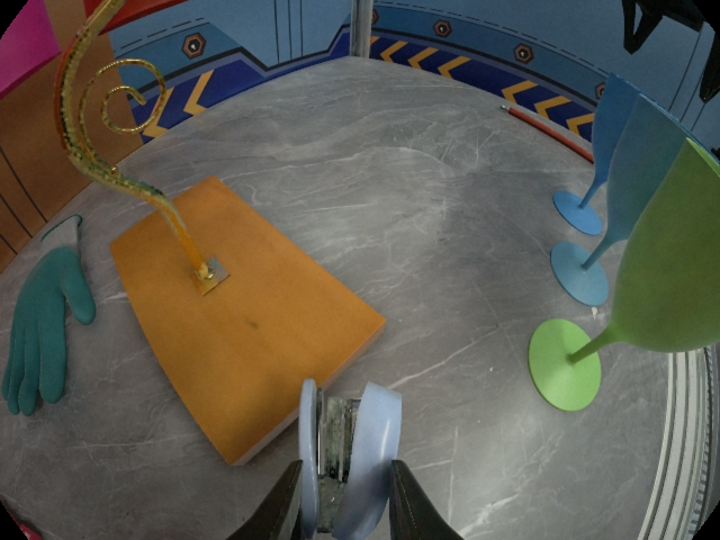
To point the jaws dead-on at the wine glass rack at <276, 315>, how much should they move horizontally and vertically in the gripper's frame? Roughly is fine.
Adjust 0.04 m left and 0.02 m up.
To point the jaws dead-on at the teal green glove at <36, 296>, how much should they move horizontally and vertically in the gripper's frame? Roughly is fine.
Adjust 0.29 m left and 0.02 m up.
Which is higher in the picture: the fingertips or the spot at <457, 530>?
The fingertips are higher in the picture.
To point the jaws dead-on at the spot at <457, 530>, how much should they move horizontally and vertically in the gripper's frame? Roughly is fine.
Adjust 0.06 m right and 0.08 m down.
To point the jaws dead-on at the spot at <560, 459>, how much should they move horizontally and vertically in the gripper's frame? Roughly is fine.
Adjust 0.14 m right and 0.07 m down.
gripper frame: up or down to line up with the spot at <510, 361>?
In the gripper frame, pointing straight at the spot at <510, 361> requires the gripper to move down.
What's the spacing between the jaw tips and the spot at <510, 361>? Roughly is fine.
The fingertips are 0.14 m from the spot at <510, 361>.
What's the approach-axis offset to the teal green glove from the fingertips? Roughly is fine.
Looks like 0.08 m.
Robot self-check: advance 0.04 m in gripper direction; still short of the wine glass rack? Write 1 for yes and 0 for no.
1
